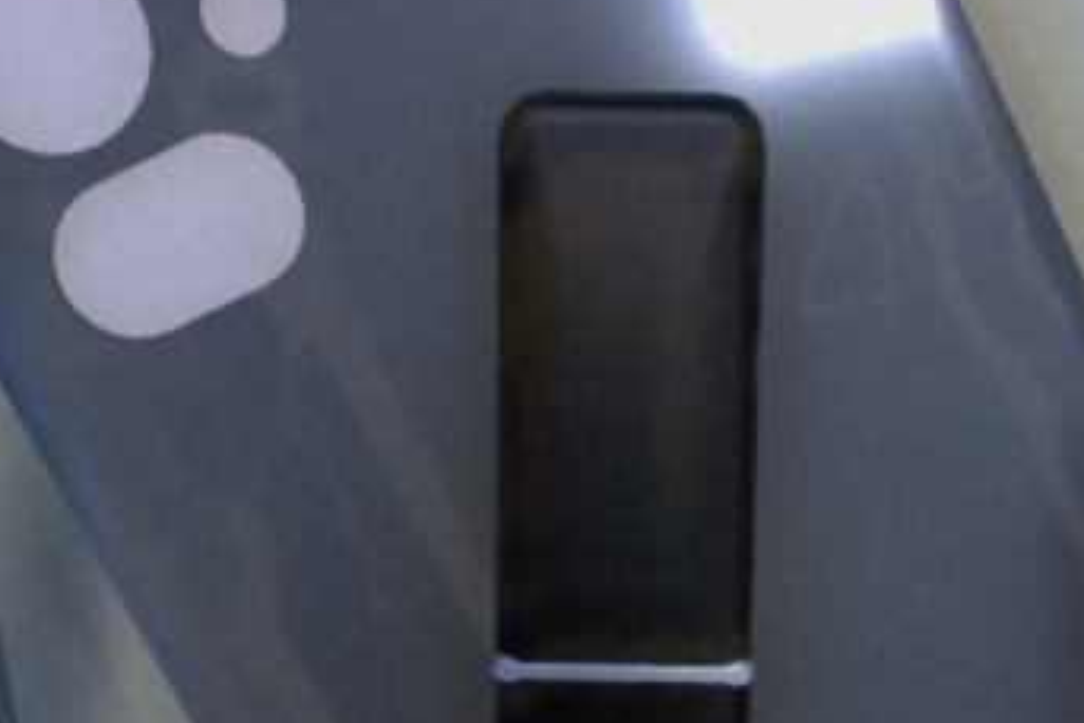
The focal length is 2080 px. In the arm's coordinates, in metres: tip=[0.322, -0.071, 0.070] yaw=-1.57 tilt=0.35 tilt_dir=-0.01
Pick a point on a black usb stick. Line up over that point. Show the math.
Black usb stick: at (648, 575)
Going straight down, the gripper lands at: (580, 521)
Error right in the picture ≈ 0.005 m
Error up in the picture ≈ -0.003 m
Picture right, in the arm's axes = (cos(yaw), sin(yaw)) = (cos(-1.57), sin(-1.57)) = (0.001, -1.000)
Picture up, in the arm's axes = (-sin(yaw), cos(yaw)) = (1.000, 0.001)
Move = error right × picture right + error up × picture up = 0.005 × (0.001, -1.000) + (-0.003) × (1.000, 0.001) = (-0.003, -0.005) m
Target = tip + move = (0.322, -0.071) + (-0.003, -0.005) = (0.319, -0.076) m
Length of the move = √((-0.003)² + (-0.005)²) = 0.006 m
Lined up before the move (within 0.02 m)? 0.006 < 0.02, so yes
